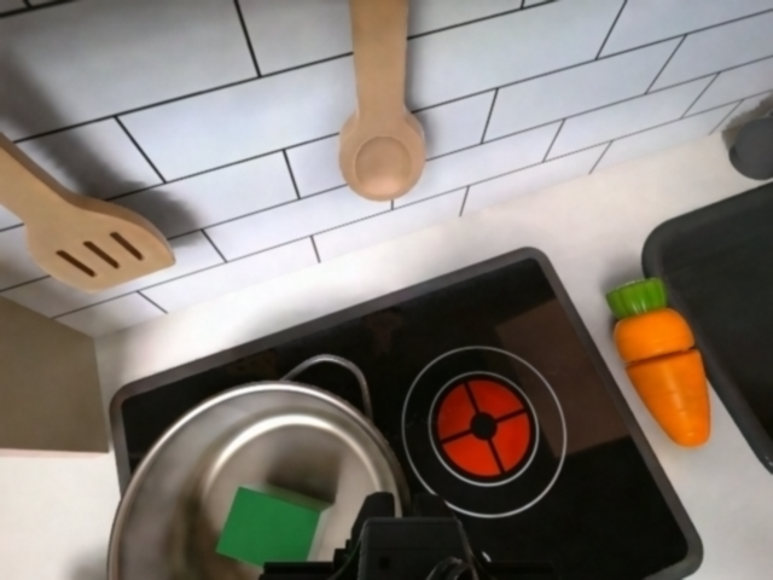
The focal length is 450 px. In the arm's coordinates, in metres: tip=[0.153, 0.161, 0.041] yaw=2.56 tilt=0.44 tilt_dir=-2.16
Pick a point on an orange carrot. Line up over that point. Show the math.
Orange carrot: at (678, 402)
Where the gripper would land: (400, 505)
Error right in the picture ~ 0.141 m
Error up in the picture ~ 0.049 m
Picture right, in the arm's axes = (cos(yaw), sin(yaw)) = (cos(2.56), sin(2.56)) = (-0.836, 0.549)
Picture up, in the arm's axes = (-sin(yaw), cos(yaw)) = (-0.549, -0.836)
Move = error right * picture right + error up * picture up = 0.141 * (-0.836, 0.549) + 0.049 * (-0.549, -0.836) = (-0.145, 0.036) m
Goal = tip + move = (0.153, 0.161) + (-0.145, 0.036) = (0.008, 0.197) m
Length of the move = sqrt((-0.145)**2 + 0.036**2) = 0.149 m
Lined up to begin with (within 0.02 m)? 0.149 >= 0.02, so no
